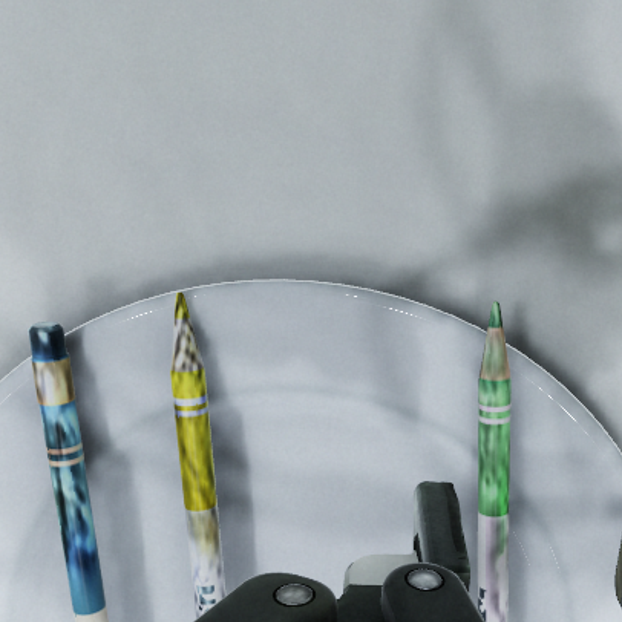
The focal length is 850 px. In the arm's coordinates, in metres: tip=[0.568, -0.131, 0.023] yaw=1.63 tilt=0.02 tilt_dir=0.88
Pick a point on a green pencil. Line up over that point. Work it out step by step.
Green pencil: at (489, 584)
Spot straight below the gripper: (515, 464)
Error right in the picture ≈ -0.005 m
Error up in the picture ≈ -0.026 m
Picture right, in the arm's axes = (cos(yaw), sin(yaw)) = (cos(1.63), sin(1.63)) = (-0.059, 0.998)
Picture up, in the arm's axes = (-sin(yaw), cos(yaw)) = (-0.998, -0.059)
Move = error right × picture right + error up × picture up = -0.005 × (-0.059, 0.998) + (-0.026) × (-0.998, -0.059) = (0.026, -0.003) m
Goal = tip + move = (0.568, -0.131) + (0.026, -0.003) = (0.594, -0.134) m
Distance to move = √(0.026² + (-0.003)²) = 0.026 m
Lined up already (within 0.02 m)? 0.026 ≥ 0.02, so no
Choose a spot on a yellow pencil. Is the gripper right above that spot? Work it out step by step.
Yellow pencil: at (199, 472)
Spot straight below the gripper: (515, 464)
Error right in the picture ≈ -0.071 m
Error up in the picture ≈ -0.003 m
Picture right, in the arm's axes = (cos(yaw), sin(yaw)) = (cos(1.63), sin(1.63)) = (-0.059, 0.998)
Picture up, in the arm's axes = (-sin(yaw), cos(yaw)) = (-0.998, -0.059)
Move = error right × picture right + error up × picture up = -0.071 × (-0.059, 0.998) + (-0.003) × (-0.998, -0.059) = (0.007, -0.071) m
Goal = tip + move = (0.568, -0.131) + (0.007, -0.071) = (0.575, -0.202) m
Distance to move = √(0.007² + (-0.071)²) = 0.071 m
Lined up (within 0.02 m)? 0.071 ≥ 0.02, so no
